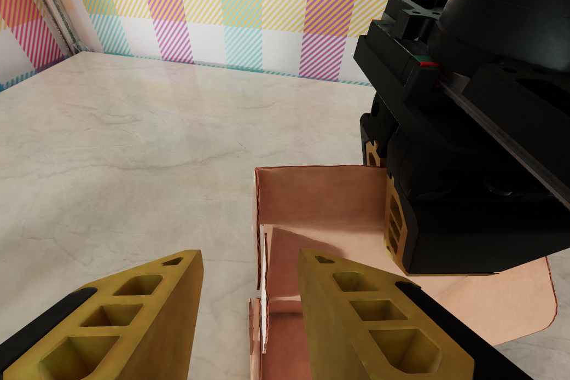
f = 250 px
### Estimate the sideways and vertical offset of the spot at pixel (222, 284) from the gripper's line of sight. No need to be exact. Answer in a sentence.
Pointing the fingers straight at the spot at pixel (222, 284) calls for a shift of 1 inch to the left and 5 inches down.

### I need to know whether the spot at pixel (262, 202) is less than 0.37 inches from the hand's fingertips.
no

### How far sideways must you move the gripper to be aligned with the spot at pixel (354, 206)? No need to be exact. Answer in a sentence.
The lateral shift required before the jaws line up with the spot at pixel (354, 206) is 2 inches to the right.

### How far forward along the gripper's axis does the spot at pixel (222, 284) sit relative to the gripper's fingertips? No need to be exact. Answer in a sentence.
Projected onto the approach axis, the distance from the fingertips to the spot at pixel (222, 284) comes to 4 inches.

### For the hand to aim right at the spot at pixel (354, 206), up or down according to its camera? Answer in a sentence.
Seen from the hand camera, aiming at the spot at pixel (354, 206) calls for a shift up.

### i need the depth for the spot at pixel (354, 206)
No need to be exact. Answer in a sentence.
Seen from the camera, the spot at pixel (354, 206) lies at a depth of 4 inches.

